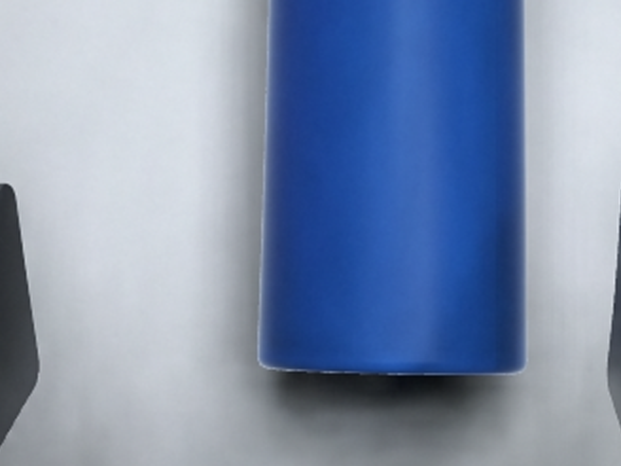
### How far into the scene is the blue cylinder @ (415, 122), counting from the camera (m)?
0.103

### Which one is deeper in the image, point (354, 80) or point (144, 65)?
point (144, 65)

### From the camera's point of view, is point (14, 250) or point (389, 438) farther away?
point (389, 438)

### Give me the depth of point (389, 167). I need it in m.
0.103

### Let me know the depth of point (319, 368). I need it in m.
0.104

### Tell me the distance between the blue cylinder @ (415, 122) and point (65, 158). I need it in m.
0.054

